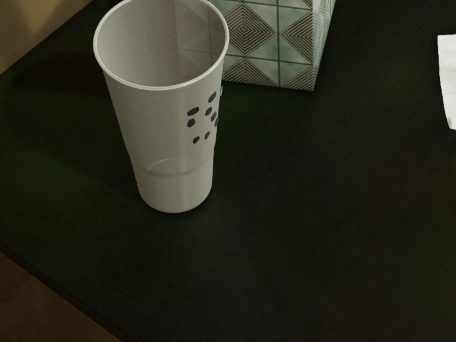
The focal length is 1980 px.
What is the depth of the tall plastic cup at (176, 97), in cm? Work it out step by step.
Physical span ≈ 8.3 cm
Opposite edges: (117, 117), (221, 83)
Span in pixels = √((221 − 117)² + (117 − 83)²) = 109 px
Depth = focal length × physical span / span in pixels = 1980 × 8.3 / 109 = 150.8 cm
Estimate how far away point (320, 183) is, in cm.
156.3
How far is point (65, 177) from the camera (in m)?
1.577
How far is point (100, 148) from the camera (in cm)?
159.6
